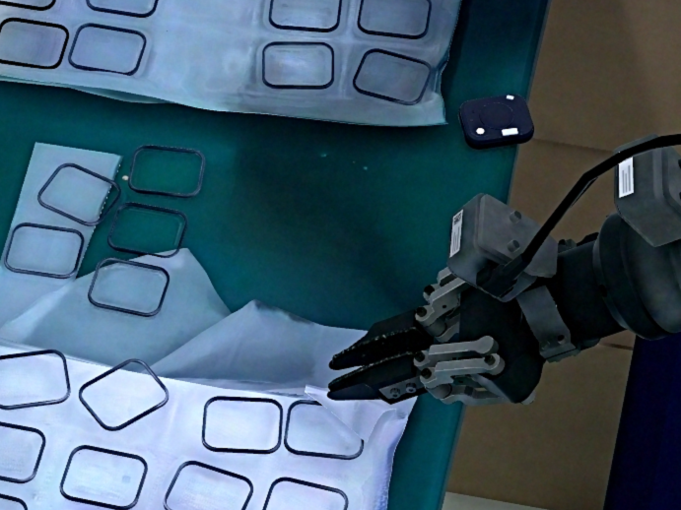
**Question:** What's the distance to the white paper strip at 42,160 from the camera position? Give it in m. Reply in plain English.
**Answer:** Its depth is about 2.19 metres.

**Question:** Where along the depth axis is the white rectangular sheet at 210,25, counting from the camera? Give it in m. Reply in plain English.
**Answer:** 2.24 metres.

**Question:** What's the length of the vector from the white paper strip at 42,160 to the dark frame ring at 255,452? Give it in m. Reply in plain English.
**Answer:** About 0.28 metres.

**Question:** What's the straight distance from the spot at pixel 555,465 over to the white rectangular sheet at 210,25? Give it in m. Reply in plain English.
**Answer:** Around 0.77 metres.

